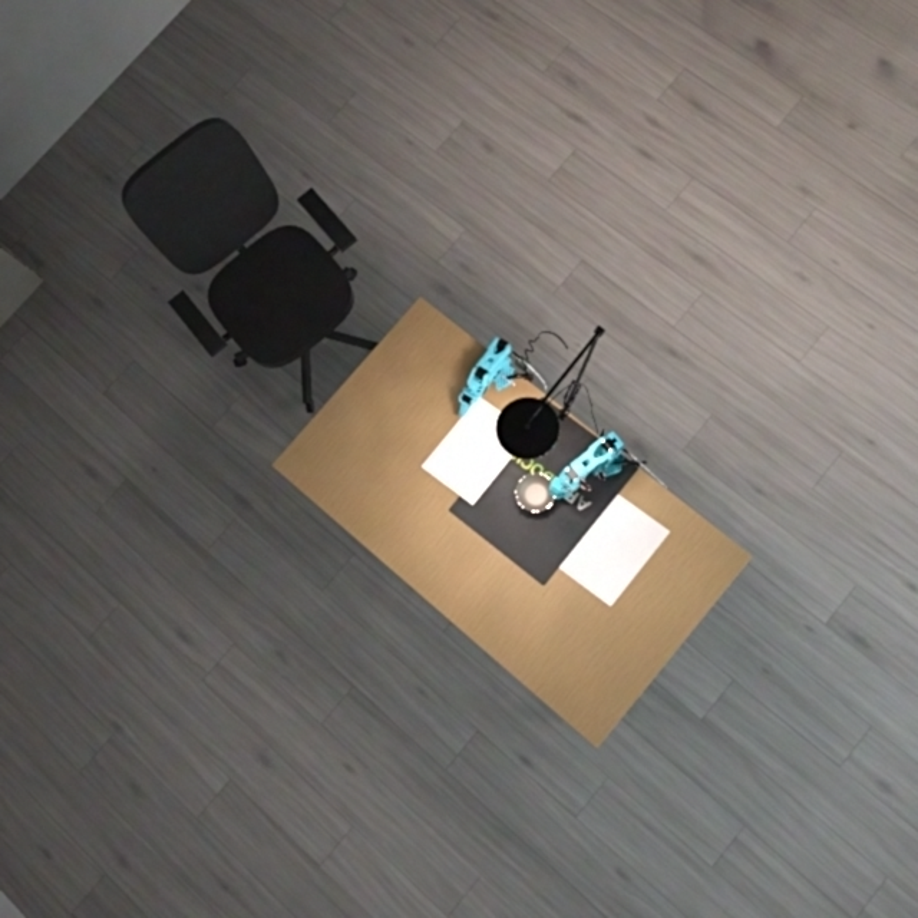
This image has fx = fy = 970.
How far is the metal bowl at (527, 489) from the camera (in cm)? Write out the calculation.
Real size ≈ 12.1 cm
Edge pixels: (535, 473), (535, 512)
Size in the image = 512 - 473 = 39 px
Depth = focal length × real size / size in the image = 970 × 12.1 / 39 = 300.9 cm
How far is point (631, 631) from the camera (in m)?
2.972
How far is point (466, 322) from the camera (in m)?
4.022
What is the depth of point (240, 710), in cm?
377.7
